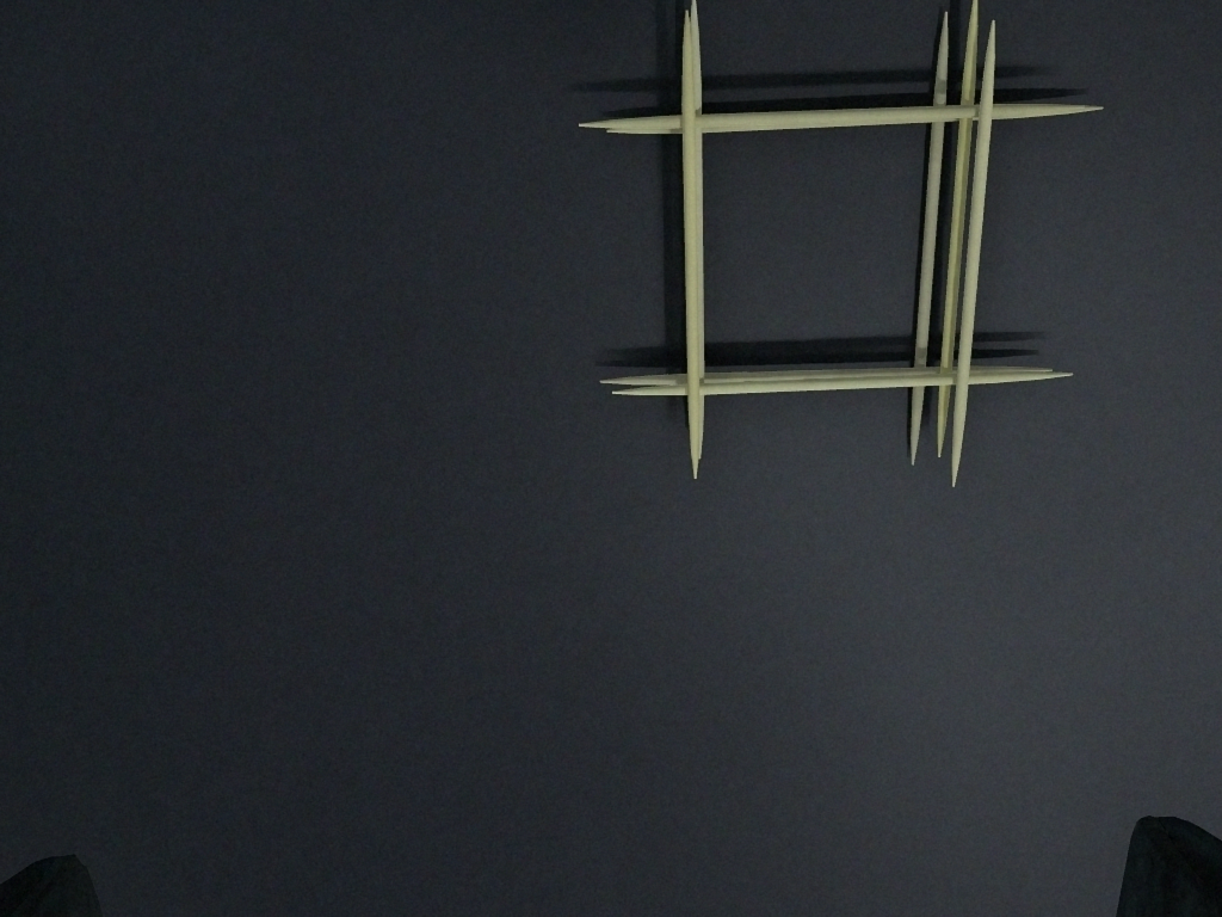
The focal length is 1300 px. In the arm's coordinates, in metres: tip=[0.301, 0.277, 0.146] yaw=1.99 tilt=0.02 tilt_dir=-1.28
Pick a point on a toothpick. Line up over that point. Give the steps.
Toothpick: at (925, 277)
Spot straight below the gripper: (612, 386)
Gap right in the picture ≈ 0.042 m
Gap up in the picture ≈ 0.015 m
Picture right, in the arm's axes = (cos(yaw), sin(yaw)) = (cos(1.99), sin(1.99)) = (-0.407, 0.913)
Picture up, in the arm's axes = (-sin(yaw), cos(yaw)) = (-0.913, -0.407)
Move = gap right × picture right + gap up × picture up = 0.042 × (-0.407, 0.913) + 0.015 × (-0.913, -0.407) = (-0.031, 0.032) m
New position = tip + move = (0.301, 0.277) + (-0.031, 0.032) = (0.270, 0.309) m
Length of the move = √((-0.031)² + 0.032²) = 0.045 m
Lined up before the move (within 0.02 m)? 0.045 ≥ 0.02, so no
